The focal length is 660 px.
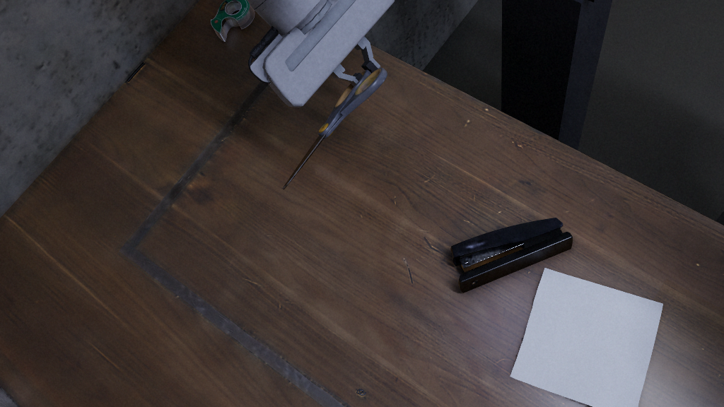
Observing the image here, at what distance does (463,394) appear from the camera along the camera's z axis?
2.706 feet

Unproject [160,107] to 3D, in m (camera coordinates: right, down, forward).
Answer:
(-0.331, -0.158, 1.091)

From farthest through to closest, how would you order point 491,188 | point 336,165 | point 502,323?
point 336,165 → point 491,188 → point 502,323

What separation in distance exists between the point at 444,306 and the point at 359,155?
26.2cm

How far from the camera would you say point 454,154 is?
37.67 inches

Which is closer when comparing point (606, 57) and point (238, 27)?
point (238, 27)

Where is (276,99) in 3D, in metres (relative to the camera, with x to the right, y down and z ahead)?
(-0.135, -0.166, 1.054)

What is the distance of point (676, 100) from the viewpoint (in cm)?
186.0

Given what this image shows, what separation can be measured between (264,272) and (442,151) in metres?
0.309

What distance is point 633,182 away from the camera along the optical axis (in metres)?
0.891

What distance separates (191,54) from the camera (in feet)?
3.683

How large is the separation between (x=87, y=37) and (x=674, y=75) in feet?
5.184

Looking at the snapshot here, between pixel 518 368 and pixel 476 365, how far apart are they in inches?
2.05

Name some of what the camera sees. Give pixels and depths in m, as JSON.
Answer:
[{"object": "white square sheet", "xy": [598, 367], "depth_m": 0.805}, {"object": "scissors", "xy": [358, 92], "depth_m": 0.838}, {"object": "black stapler", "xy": [549, 243], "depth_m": 0.840}]

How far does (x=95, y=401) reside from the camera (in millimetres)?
911

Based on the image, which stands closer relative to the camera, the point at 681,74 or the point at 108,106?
the point at 108,106

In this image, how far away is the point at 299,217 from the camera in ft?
3.163

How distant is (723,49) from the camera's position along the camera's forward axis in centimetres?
189.4
